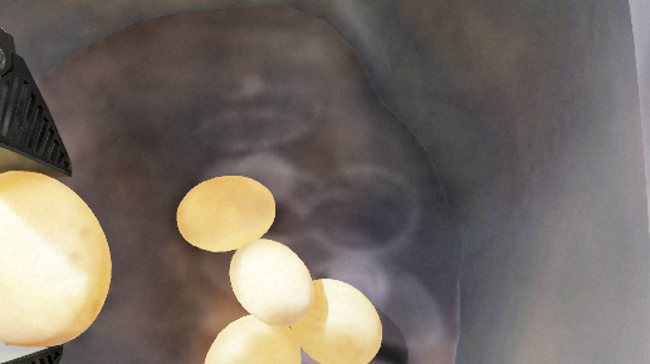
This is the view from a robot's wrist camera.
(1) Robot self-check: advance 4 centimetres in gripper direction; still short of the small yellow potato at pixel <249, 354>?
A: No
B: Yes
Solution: B: Yes
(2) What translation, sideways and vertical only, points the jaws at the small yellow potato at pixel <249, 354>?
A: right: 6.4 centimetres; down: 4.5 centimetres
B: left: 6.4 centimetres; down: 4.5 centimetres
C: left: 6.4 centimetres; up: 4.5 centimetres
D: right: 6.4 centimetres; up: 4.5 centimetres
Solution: A: right: 6.4 centimetres; down: 4.5 centimetres
